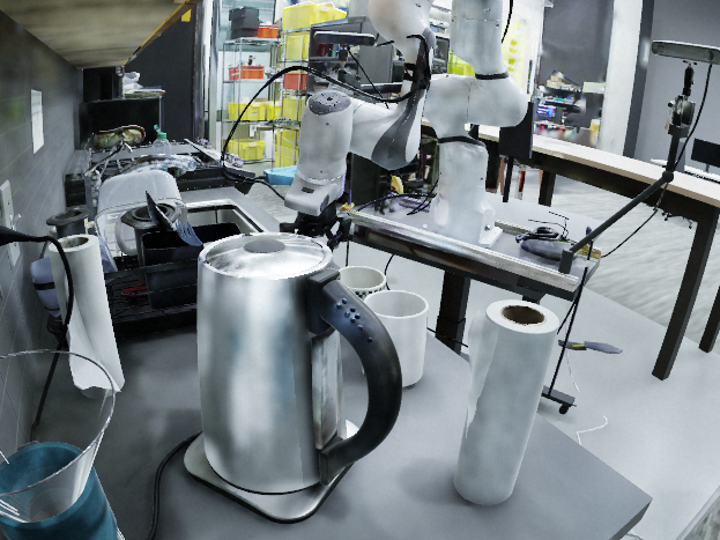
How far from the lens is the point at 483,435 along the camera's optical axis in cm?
41.6

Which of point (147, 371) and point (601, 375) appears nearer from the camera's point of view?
point (147, 371)

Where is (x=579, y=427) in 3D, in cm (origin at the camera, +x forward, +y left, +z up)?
(182.1, -91.7, -66.3)

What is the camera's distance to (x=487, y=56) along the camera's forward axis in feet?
3.016

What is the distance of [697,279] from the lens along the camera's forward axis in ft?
6.290

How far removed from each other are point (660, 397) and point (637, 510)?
78.70 inches

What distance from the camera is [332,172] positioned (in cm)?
79.9

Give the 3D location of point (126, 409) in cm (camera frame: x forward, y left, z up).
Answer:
(55.4, 30.1, -17.4)

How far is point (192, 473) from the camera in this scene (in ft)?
1.489

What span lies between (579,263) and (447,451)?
72.5cm

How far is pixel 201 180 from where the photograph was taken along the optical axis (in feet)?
5.439

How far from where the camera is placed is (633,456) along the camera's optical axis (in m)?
1.629

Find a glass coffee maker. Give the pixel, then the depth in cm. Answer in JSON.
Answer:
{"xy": [43, 414], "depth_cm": 28.3}

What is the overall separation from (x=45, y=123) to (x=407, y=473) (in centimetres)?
115.0

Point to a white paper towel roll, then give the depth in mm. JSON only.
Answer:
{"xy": [505, 424], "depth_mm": 402}

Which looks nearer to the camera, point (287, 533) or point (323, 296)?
point (323, 296)

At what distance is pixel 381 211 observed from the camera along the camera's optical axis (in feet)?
4.792

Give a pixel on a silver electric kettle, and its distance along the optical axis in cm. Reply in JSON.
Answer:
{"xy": [289, 434], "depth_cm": 41.1}

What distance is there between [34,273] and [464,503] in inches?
26.00

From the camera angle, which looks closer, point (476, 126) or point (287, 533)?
point (287, 533)
